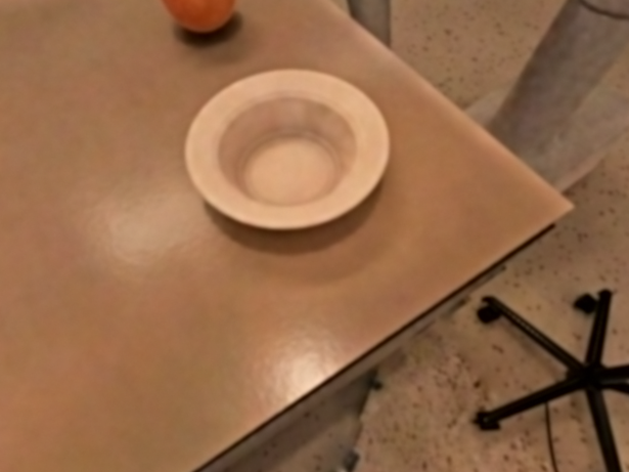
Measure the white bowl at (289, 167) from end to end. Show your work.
Physical size ≈ 15.3 cm
Opposite edges: (185, 148), (388, 148)
Size in the image = 388 - 185 = 203 px
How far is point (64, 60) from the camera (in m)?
0.37
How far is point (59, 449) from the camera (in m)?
0.22
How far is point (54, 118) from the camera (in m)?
0.34
